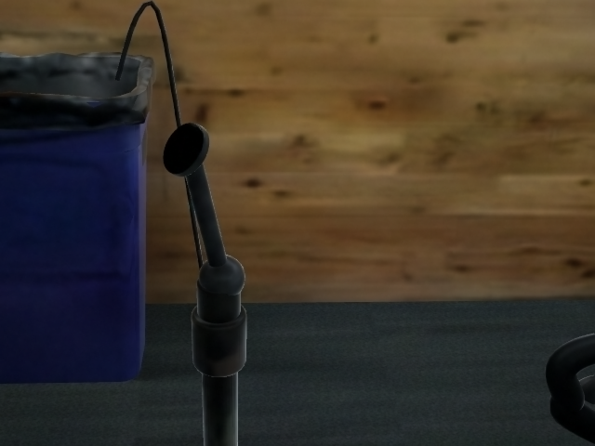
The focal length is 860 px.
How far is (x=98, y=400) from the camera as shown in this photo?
203.4 cm

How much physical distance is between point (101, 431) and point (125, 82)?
2.599ft

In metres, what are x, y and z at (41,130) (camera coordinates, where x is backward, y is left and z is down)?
(-1.725, 0.516, -0.186)

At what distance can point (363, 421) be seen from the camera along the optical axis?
1.99 m

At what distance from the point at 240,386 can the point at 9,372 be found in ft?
1.82

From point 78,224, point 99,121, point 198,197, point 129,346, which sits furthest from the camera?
point 129,346

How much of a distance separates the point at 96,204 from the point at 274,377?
63.4 cm

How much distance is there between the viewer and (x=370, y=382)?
211.1 centimetres

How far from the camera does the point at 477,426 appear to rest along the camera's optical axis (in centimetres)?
198.5

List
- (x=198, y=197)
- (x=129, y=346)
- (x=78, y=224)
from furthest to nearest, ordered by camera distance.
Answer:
(x=129, y=346) → (x=78, y=224) → (x=198, y=197)

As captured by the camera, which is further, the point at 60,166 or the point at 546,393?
the point at 546,393

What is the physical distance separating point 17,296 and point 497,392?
1.16 m

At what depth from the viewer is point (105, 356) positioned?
2047mm

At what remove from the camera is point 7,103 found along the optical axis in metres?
1.68

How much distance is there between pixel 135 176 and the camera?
5.971ft

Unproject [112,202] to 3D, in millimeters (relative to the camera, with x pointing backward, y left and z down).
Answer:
(-1823, 395, -45)

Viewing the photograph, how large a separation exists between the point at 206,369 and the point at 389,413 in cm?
152.3

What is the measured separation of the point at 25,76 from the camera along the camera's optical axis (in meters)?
1.92

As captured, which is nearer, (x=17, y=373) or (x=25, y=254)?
(x=25, y=254)

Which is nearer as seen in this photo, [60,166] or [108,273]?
[60,166]

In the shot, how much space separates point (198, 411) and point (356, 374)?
1.327ft

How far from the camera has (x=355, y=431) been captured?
1.96m

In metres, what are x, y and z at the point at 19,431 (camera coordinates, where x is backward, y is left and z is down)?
(-1.937, 0.629, 0.472)
